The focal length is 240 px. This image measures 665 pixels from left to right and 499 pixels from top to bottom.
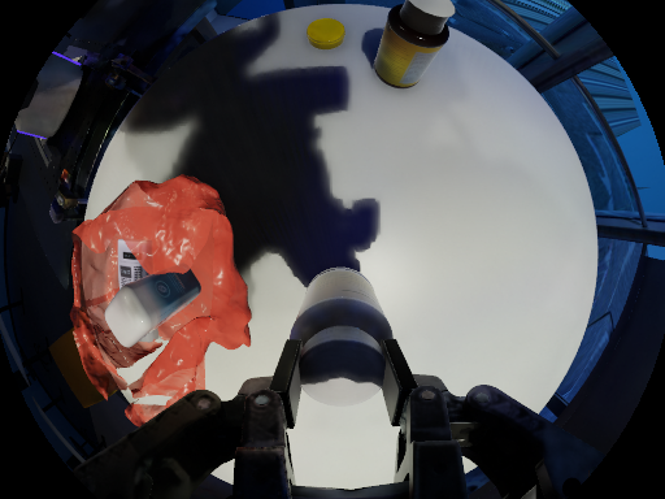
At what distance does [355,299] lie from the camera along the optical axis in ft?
0.371

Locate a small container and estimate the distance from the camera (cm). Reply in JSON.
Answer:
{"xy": [127, 322], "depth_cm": 12.6}

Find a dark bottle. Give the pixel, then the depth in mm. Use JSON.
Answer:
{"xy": [425, 31], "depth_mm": 107}

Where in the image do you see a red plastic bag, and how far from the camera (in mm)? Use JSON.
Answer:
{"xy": [183, 203], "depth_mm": 180}

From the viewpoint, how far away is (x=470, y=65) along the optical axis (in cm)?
18.4

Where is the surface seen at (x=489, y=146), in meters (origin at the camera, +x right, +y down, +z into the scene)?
(0.170, -0.112, 0.200)

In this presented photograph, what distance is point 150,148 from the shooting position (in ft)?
0.655

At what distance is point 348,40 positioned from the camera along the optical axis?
0.183m

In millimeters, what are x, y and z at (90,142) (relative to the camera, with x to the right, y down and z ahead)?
(-383, -169, 202)

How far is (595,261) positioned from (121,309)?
0.620 meters

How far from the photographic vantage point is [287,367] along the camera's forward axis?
82mm

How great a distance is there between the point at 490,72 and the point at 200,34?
0.969 metres

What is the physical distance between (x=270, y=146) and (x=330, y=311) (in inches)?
6.60

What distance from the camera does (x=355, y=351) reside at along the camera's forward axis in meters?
0.089

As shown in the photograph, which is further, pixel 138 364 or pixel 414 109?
pixel 138 364

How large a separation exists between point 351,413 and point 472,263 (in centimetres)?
23.5

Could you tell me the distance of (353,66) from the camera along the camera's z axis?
18.9 cm

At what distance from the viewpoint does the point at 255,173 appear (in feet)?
0.679

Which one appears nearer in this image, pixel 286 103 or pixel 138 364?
pixel 286 103
